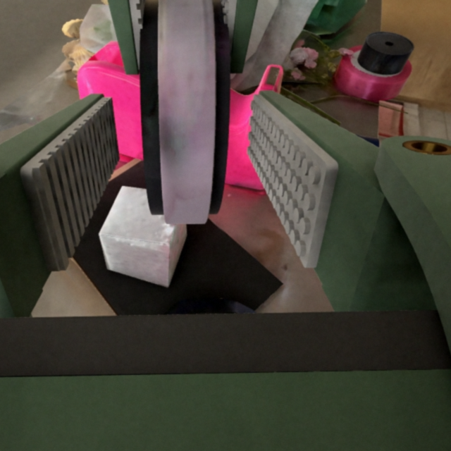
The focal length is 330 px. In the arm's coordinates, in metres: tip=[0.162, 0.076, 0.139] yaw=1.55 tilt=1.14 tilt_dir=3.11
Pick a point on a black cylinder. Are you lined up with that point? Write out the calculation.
Black cylinder: pixel (377, 53)
Spot straight below the gripper: (184, 212)
Gap right in the image ≈ 0.214 m
Gap up in the image ≈ 0.262 m
Image right, in the arm's axes = (cos(yaw), sin(yaw)) = (cos(1.55), sin(1.55)) = (0.021, 1.000)
Image up, in the arm's axes = (-sin(yaw), cos(yaw)) = (-1.000, 0.021)
Move = gap right × image right + gap up × image up = 0.214 × (0.021, 1.000) + 0.262 × (-1.000, 0.021) = (-0.258, 0.220) m
Target = tip + move = (0.162, 0.076) + (-0.258, 0.220) = (-0.096, 0.296) m
Length of the move = √((-0.258)² + 0.220²) = 0.339 m
Lined up (within 0.02 m)? 0.339 ≥ 0.02, so no
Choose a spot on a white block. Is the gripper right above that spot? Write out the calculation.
White block: pixel (128, 243)
Spot straight below the gripper: (184, 212)
Gap right in the image ≈ -0.039 m
Gap up in the image ≈ 0.024 m (measured in the arm's xy plane; from this camera angle, the point appears below the landing spot)
Image right, in the arm's axes = (cos(yaw), sin(yaw)) = (cos(1.55), sin(1.55)) = (0.021, 1.000)
Image up, in the arm's axes = (-sin(yaw), cos(yaw)) = (-1.000, 0.021)
Move = gap right × image right + gap up × image up = -0.039 × (0.021, 1.000) + 0.024 × (-1.000, 0.021) = (-0.025, -0.038) m
Target = tip + move = (0.162, 0.076) + (-0.025, -0.038) = (0.137, 0.038) m
Length of the move = √((-0.025)² + (-0.038)²) = 0.045 m
Lined up (within 0.02 m)? 0.045 ≥ 0.02, so no
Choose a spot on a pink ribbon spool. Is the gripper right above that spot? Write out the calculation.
Pink ribbon spool: pixel (369, 82)
Spot straight below the gripper: (184, 212)
Gap right in the image ≈ 0.211 m
Gap up in the image ≈ 0.247 m
Image right, in the arm's axes = (cos(yaw), sin(yaw)) = (cos(1.55), sin(1.55)) = (0.021, 1.000)
Image up, in the arm's axes = (-sin(yaw), cos(yaw)) = (-1.000, 0.021)
Move = gap right × image right + gap up × image up = 0.211 × (0.021, 1.000) + 0.247 × (-1.000, 0.021) = (-0.243, 0.216) m
Target = tip + move = (0.162, 0.076) + (-0.243, 0.216) = (-0.081, 0.292) m
Length of the move = √((-0.243)² + 0.216²) = 0.325 m
Lined up (within 0.02 m)? 0.325 ≥ 0.02, so no
